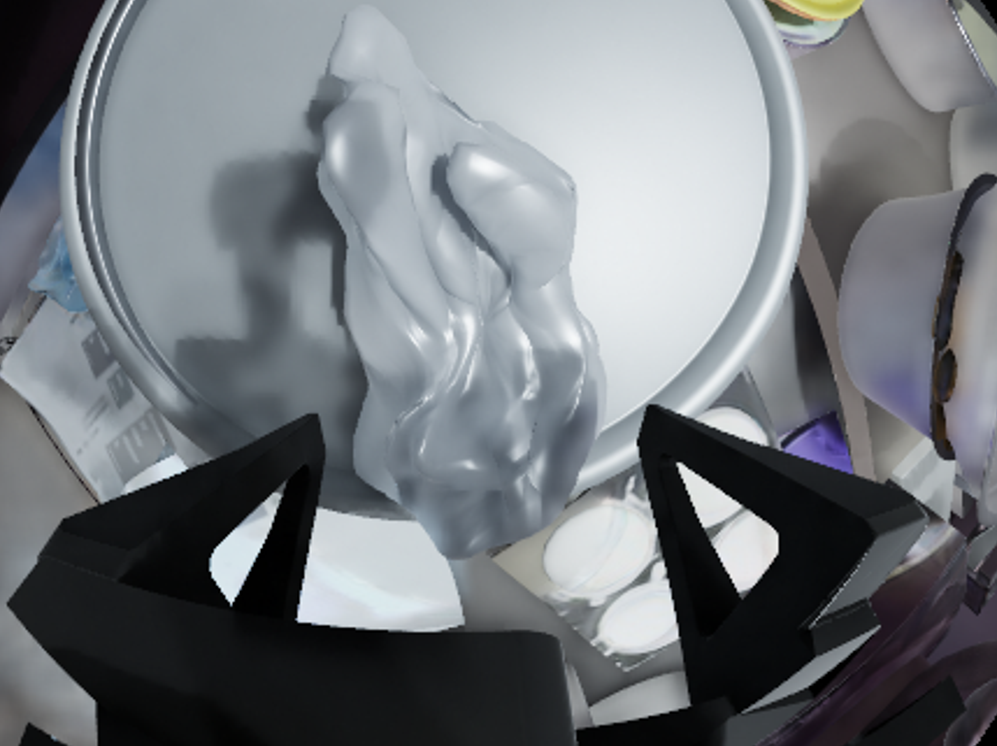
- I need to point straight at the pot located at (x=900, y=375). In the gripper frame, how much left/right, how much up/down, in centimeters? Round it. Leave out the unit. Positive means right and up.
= 41, -6
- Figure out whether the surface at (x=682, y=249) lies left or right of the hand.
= right
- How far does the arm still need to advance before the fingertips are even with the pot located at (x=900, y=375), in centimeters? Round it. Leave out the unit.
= 13
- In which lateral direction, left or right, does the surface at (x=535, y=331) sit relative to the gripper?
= right
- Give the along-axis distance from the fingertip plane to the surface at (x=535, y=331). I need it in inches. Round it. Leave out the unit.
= 1
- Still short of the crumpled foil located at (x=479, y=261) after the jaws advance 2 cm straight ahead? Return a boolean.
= true
